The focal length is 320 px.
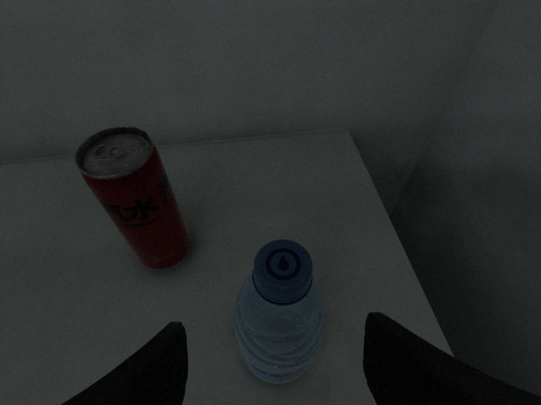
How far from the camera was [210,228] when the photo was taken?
369 millimetres

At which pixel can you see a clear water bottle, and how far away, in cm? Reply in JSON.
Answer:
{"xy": [274, 339], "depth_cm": 18.4}

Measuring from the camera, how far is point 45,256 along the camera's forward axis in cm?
34.6

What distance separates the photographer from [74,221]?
0.374 metres

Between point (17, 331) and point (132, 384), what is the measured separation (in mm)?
319

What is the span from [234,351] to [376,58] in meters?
0.371

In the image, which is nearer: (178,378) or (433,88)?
(178,378)

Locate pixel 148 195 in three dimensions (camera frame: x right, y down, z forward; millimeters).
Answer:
(-94, -5, 246)

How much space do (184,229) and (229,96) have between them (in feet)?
0.613

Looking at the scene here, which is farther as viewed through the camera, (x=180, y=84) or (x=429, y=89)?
(x=429, y=89)

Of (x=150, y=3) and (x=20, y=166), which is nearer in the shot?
(x=150, y=3)

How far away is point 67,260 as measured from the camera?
1.126ft

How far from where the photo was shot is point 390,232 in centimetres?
36.6

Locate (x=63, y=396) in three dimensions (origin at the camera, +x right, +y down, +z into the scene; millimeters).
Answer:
(-173, 163, 266)

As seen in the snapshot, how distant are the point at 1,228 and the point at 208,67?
30.5 cm

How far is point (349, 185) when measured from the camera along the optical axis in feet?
1.345

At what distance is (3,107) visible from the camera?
37.2cm

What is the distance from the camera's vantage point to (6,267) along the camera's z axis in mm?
338

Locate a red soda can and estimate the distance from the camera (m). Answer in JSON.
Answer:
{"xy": [143, 208], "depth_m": 0.250}
